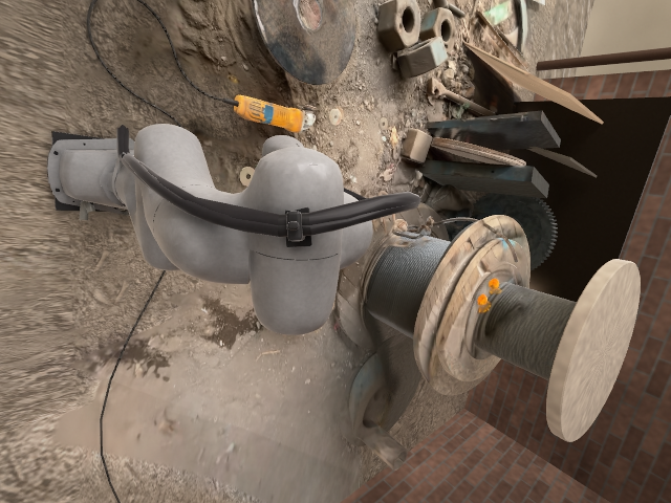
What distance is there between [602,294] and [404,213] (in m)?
0.855

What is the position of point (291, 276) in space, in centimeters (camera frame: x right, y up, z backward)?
(-4.7, -2.6, -36.1)

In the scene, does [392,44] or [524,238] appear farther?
[524,238]

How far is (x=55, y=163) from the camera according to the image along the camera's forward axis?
2.399ft

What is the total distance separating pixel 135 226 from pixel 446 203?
1380 mm

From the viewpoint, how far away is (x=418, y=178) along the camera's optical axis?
1579mm

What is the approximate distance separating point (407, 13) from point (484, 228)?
0.834m

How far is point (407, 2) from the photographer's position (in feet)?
3.877

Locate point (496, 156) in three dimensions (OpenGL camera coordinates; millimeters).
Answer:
(634, 374, -1329)

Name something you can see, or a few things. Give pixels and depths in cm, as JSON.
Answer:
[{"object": "hexagonal metal block", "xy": [402, 29], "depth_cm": 119.4}, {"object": "yellow angle grinder", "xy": [249, 106], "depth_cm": 94.7}, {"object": "wire rope spool", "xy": [437, 303], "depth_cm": 111.9}, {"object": "rusty metal disc", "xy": [323, 53], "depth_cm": 102.2}, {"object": "sand coloured block", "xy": [418, 148], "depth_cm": 148.8}]

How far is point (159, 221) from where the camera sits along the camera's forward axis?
394 millimetres

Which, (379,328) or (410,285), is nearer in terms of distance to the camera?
(410,285)

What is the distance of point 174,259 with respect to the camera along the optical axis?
1.239 feet

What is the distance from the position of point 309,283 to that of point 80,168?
64.8 cm

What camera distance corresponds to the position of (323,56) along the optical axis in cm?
102.4

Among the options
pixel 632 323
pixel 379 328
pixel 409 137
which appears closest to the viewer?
pixel 632 323

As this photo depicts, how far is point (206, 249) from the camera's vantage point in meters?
0.363

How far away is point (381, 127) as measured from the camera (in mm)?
1375
